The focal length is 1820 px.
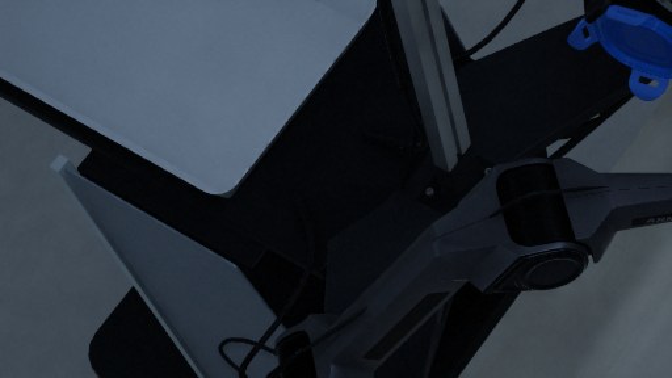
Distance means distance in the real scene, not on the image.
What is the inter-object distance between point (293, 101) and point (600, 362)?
45.8 centimetres

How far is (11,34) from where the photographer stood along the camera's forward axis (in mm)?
2125

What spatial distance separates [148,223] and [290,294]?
0.180 m

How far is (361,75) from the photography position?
200.8 centimetres

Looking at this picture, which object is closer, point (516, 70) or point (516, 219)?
point (516, 219)

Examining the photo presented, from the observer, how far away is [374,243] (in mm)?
1871

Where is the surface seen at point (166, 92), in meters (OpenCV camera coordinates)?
(-0.191, -0.108, 2.041)

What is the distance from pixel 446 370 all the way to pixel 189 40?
482mm

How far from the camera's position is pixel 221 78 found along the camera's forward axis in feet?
6.685

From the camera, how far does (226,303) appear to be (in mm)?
2052

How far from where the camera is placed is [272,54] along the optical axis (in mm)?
2041

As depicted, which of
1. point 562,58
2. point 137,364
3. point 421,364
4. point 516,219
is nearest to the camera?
point 516,219

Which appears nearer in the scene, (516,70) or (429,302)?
(429,302)

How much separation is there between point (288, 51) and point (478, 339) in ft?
1.338

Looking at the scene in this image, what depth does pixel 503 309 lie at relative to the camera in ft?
7.079

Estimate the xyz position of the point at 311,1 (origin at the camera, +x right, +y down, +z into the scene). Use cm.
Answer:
(-2.8, -21.3, 206.9)

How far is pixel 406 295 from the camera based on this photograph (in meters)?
1.512
